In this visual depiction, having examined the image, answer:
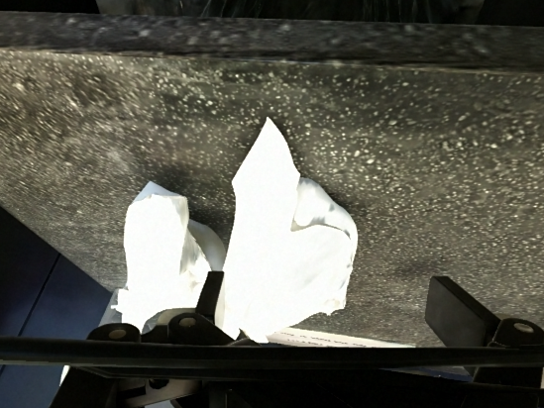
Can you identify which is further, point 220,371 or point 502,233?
point 502,233

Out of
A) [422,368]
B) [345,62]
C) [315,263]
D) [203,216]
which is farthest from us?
[422,368]

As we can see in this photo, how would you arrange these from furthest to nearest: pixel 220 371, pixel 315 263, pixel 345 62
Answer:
pixel 315 263 > pixel 345 62 > pixel 220 371

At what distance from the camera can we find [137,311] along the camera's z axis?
0.949 ft

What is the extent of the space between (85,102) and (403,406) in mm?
216

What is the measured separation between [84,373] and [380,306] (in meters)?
0.390

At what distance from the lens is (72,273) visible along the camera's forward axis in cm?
80.1

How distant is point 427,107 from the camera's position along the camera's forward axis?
18.0cm

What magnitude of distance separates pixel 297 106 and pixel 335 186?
72mm

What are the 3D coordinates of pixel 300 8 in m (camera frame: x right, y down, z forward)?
(0.066, -0.452, 0.861)

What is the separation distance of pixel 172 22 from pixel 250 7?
0.621 m

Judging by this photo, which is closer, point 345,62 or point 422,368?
point 345,62

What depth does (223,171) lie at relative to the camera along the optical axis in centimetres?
25.1

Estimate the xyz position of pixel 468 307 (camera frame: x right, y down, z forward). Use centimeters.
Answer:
(6.8, 3.6, 13.0)

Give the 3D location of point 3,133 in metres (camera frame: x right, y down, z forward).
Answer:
(-0.187, -0.049, 0.252)

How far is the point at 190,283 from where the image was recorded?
0.916 feet

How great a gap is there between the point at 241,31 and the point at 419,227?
0.182 m

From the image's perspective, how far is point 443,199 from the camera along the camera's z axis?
0.784 feet

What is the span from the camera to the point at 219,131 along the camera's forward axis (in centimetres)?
21.7

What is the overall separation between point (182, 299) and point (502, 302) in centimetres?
30.5

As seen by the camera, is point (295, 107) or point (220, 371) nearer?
point (220, 371)

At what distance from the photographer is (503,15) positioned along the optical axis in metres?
0.334

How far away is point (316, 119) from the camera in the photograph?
197mm
